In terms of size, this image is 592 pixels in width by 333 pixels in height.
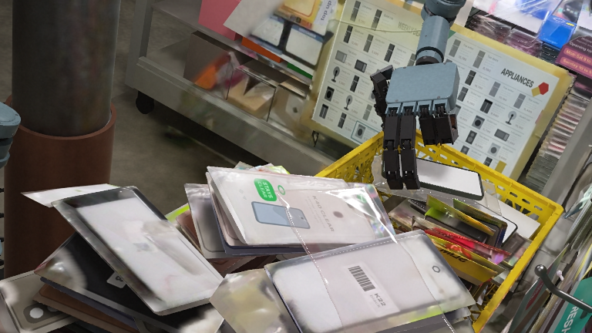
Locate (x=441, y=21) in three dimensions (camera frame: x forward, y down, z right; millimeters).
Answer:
(1239, -250, 251)

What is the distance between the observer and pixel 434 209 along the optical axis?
3.369 feet

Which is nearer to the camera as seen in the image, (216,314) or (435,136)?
(216,314)

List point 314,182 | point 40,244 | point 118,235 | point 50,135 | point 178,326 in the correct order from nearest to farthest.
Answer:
point 178,326, point 118,235, point 314,182, point 50,135, point 40,244

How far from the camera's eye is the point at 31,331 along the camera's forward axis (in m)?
0.620

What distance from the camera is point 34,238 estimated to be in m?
1.089

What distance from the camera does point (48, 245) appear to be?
1096mm

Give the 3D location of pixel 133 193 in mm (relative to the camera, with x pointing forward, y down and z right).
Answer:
(721, 28, -163)

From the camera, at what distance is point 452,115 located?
116.9cm

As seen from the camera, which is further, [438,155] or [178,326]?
[438,155]

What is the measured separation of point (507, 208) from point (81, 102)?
0.741 m

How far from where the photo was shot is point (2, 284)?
0.655 m

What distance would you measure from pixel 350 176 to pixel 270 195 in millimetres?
557

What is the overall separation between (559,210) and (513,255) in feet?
0.489

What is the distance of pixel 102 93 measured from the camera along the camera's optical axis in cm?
100.2

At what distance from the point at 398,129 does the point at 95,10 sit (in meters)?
0.486

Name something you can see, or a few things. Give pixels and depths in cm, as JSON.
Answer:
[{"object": "packaged case", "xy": [239, 304], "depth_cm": 59.4}, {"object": "phone case", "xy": [438, 188], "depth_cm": 116.8}, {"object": "yellow plastic crate", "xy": [553, 212], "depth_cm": 121.6}, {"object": "clear plastic package", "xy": [381, 272], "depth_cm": 63.9}]

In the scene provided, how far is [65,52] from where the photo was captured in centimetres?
92.5
